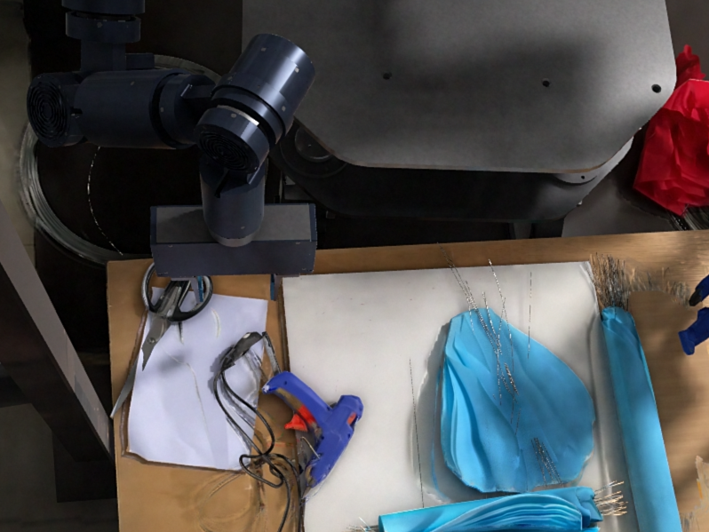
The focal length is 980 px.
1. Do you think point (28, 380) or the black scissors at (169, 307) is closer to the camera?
Point (28, 380).
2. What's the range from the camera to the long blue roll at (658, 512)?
Around 112 centimeters.
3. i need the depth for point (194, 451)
Around 113 centimeters.
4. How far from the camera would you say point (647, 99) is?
Around 120 centimeters.
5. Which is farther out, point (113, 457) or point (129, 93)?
Point (113, 457).
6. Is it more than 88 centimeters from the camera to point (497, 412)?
Yes.
